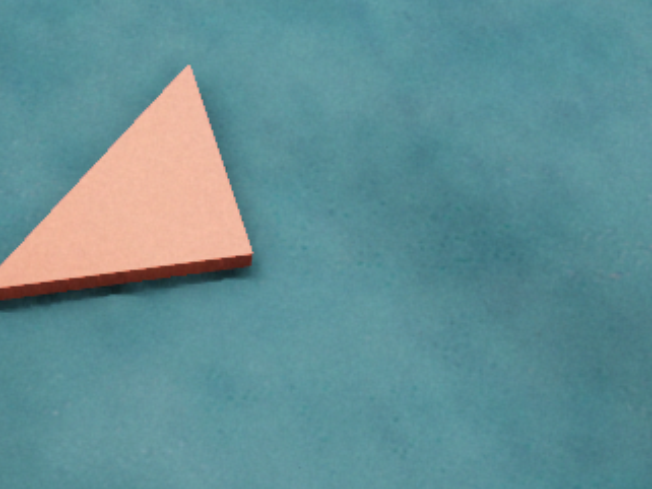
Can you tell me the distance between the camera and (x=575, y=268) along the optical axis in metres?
0.668

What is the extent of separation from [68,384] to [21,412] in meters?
0.015

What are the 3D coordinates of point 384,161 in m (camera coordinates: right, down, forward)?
(0.016, -0.022, 0.686)

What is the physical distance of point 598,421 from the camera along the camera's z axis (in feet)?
2.080

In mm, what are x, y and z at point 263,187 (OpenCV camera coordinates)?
(-17, -15, 674)

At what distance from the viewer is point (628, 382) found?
0.644 m

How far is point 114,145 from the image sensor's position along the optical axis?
67.0 cm

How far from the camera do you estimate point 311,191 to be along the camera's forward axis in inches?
26.59

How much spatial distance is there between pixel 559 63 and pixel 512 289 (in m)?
0.088

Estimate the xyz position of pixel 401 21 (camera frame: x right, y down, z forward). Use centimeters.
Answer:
(2.1, -6.3, 72.4)

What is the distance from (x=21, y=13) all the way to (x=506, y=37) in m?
0.137

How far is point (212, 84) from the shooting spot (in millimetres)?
698

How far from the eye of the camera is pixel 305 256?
2.163 ft

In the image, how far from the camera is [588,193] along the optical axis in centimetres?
68.7

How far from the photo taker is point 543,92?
0.712 meters
